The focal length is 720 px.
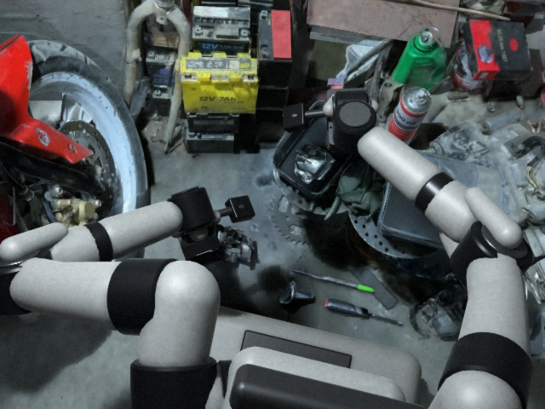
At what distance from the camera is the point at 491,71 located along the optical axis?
1578 millimetres

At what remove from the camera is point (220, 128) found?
1.537 m

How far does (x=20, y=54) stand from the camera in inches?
47.66

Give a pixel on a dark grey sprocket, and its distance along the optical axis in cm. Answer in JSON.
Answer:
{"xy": [312, 221], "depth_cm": 159.5}

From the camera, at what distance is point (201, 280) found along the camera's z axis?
777mm

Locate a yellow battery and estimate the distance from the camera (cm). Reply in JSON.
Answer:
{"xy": [237, 95], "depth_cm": 142.6}

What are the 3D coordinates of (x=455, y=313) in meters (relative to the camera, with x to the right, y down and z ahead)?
(0.381, 0.228, 1.498)

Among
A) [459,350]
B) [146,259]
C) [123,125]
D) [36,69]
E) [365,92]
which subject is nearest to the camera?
[459,350]

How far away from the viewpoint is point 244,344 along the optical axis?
1292 mm

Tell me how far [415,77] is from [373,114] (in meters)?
0.643

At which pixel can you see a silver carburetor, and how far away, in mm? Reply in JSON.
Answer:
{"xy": [318, 162], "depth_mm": 1317}

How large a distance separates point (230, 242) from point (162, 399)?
2.490ft

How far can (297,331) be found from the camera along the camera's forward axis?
1.320 m

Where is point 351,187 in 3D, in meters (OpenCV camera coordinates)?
(0.144, -0.030, 1.315)

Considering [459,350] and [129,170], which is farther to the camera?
[129,170]

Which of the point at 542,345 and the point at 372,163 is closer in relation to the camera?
the point at 372,163

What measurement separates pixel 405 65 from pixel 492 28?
20.9cm

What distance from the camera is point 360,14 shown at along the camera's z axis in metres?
1.593

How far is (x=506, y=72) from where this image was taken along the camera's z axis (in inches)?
62.60

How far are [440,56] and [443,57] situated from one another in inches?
0.44
